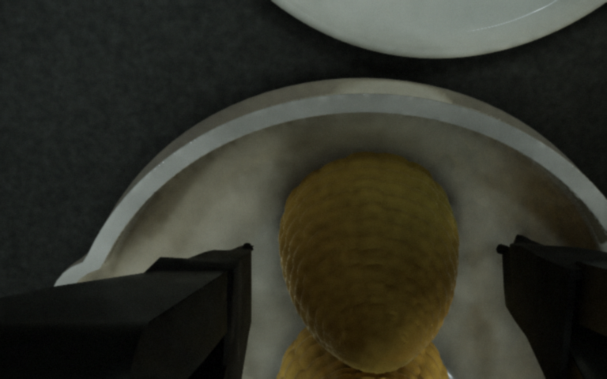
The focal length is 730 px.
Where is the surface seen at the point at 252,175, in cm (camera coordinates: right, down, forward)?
(-1.0, -0.3, 15.0)

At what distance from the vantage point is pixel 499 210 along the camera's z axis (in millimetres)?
152

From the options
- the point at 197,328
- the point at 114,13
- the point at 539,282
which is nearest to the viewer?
the point at 197,328

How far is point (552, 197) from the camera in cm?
14.2

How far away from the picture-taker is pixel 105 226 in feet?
0.419

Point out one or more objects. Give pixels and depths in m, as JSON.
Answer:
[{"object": "yellow ribbed dome", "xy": [350, 291], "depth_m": 0.125}]

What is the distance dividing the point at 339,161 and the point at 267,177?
0.016 metres

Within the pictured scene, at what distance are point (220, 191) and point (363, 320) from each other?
44 mm

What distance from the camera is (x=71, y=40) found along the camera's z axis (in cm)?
14.7

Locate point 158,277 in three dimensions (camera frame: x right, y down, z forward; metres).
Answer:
(-0.021, 0.012, 0.103)

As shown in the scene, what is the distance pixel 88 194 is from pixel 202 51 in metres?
0.041

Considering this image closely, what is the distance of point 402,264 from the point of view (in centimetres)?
12.7

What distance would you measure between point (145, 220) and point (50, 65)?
0.038 m

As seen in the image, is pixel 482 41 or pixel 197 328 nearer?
pixel 197 328

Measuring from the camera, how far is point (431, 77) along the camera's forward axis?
0.150 metres

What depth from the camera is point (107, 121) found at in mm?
154

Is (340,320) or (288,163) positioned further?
(288,163)

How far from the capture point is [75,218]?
16.2 centimetres
